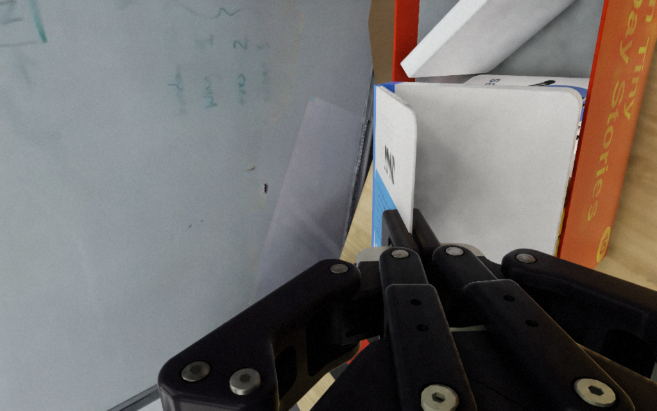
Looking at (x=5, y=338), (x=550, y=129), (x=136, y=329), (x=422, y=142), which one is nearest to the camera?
(x=550, y=129)

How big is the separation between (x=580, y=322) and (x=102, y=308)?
0.901 m

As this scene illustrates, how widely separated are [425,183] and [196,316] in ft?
3.061

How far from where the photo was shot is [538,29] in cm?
27.1

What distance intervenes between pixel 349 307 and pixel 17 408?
0.970m

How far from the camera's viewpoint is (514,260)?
4.69 inches

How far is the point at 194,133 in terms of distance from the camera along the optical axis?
818mm

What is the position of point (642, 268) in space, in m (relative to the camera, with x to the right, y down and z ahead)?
(0.194, 0.039, 0.268)

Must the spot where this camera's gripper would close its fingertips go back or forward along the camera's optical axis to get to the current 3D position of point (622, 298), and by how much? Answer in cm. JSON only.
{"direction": "back", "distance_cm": 7.0}

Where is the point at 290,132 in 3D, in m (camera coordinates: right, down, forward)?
(-0.086, -0.166, 0.988)

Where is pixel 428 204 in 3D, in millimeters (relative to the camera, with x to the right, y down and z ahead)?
(50, 0, 218)

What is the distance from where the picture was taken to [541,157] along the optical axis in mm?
182

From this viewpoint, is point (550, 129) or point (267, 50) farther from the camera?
point (267, 50)

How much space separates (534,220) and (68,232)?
0.759 metres

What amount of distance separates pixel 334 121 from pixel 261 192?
0.255 metres

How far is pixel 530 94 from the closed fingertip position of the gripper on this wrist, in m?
0.078

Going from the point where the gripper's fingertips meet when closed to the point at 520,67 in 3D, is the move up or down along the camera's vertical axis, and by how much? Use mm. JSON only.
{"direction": "up", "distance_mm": 102}

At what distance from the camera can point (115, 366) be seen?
92.6 centimetres

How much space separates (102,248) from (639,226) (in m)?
0.800

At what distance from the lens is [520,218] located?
0.640 ft

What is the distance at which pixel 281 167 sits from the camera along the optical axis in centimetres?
101.4

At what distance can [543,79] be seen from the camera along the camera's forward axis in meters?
0.272

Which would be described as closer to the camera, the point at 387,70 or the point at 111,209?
the point at 111,209

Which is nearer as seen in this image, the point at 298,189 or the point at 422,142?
the point at 422,142

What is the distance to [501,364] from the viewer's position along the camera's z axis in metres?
0.084

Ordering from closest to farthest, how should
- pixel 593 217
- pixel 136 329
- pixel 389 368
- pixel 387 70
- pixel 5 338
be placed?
pixel 389 368
pixel 593 217
pixel 5 338
pixel 136 329
pixel 387 70

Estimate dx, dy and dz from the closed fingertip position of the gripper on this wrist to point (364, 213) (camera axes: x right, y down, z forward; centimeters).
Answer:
(0.9, -0.2, 26.0)
